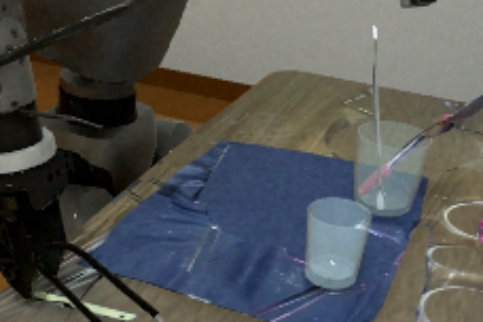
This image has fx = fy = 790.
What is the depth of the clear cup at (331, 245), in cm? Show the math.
Actual span: about 7.5 cm
Endpoints: (321, 285), (343, 199)
Span in pixels = sqrt((343 - 321)^2 + (285 - 199)^2) = 89 px
Distance = focal length * actual span / span in pixels = 790 * 7.5 / 89 = 66.6 cm
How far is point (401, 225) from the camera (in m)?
0.75
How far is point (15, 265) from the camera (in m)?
0.55
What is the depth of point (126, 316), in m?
0.58
